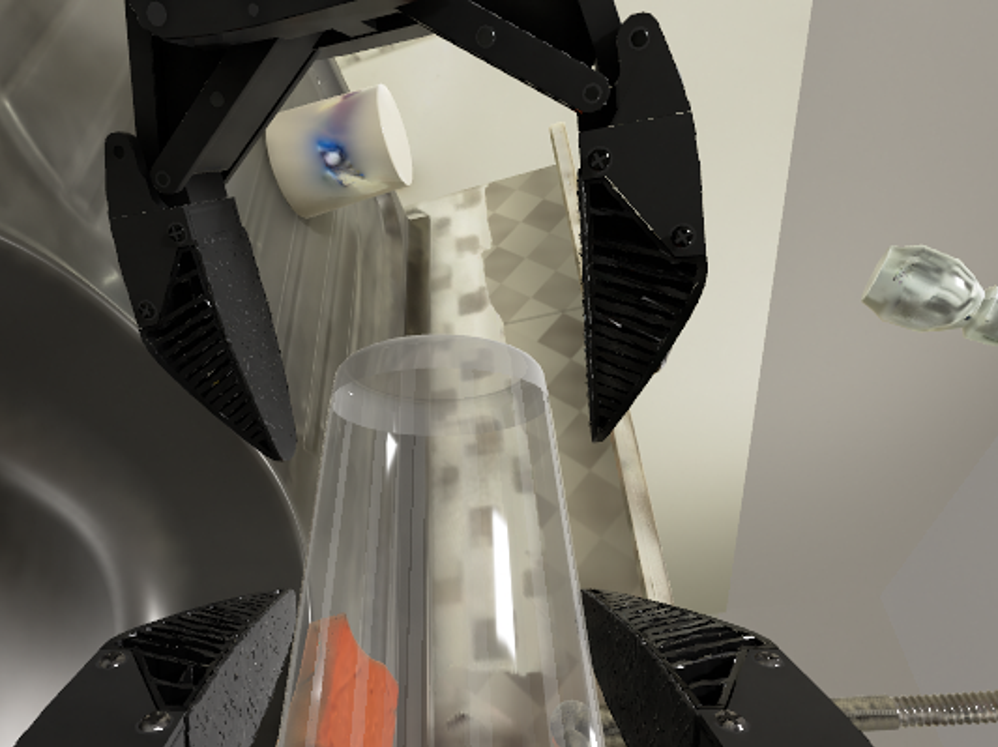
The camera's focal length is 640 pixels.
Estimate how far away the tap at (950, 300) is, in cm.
29.3
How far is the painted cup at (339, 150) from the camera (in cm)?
47.4
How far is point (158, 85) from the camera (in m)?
0.159
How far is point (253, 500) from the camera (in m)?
0.386
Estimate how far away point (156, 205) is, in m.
0.164
